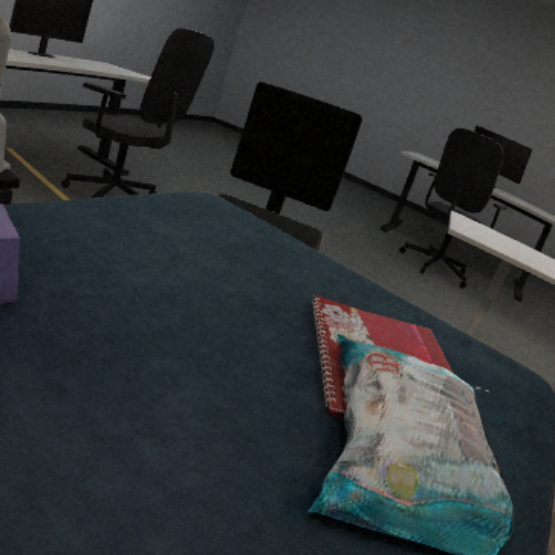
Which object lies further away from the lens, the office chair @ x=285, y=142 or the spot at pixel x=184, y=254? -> the office chair @ x=285, y=142
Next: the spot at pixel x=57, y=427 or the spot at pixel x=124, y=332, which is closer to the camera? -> the spot at pixel x=57, y=427
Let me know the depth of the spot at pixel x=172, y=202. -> 72.0 centimetres
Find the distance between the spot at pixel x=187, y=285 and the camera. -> 50.3 centimetres
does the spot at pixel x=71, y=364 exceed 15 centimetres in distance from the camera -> yes
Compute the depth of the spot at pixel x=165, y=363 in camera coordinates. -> 37.4 centimetres
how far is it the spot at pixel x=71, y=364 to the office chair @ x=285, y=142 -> 145.8 centimetres
